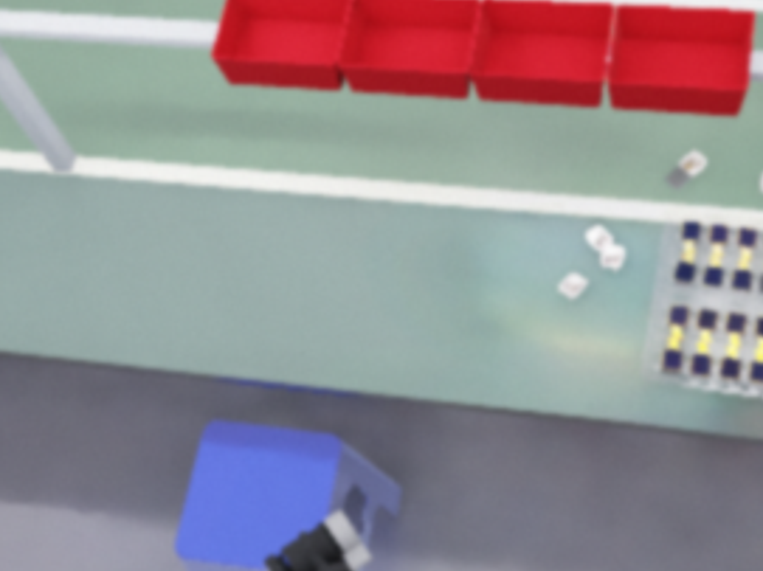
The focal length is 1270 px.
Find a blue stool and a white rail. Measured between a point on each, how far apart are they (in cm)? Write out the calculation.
Blue stool: pixel (299, 490), depth ≈ 254.0 cm
White rail: pixel (344, 187), depth ≈ 246.6 cm
Difference across the image ≈ 60.5 cm
Depth difference = 254.0 - 246.6 = 7.4 cm
Distance = √(difference across the image² + depth difference²) = √(60.5² + 7.4²) = 61.0 cm
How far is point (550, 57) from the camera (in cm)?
195.3
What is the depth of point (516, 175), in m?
2.422
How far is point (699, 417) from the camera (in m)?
2.180
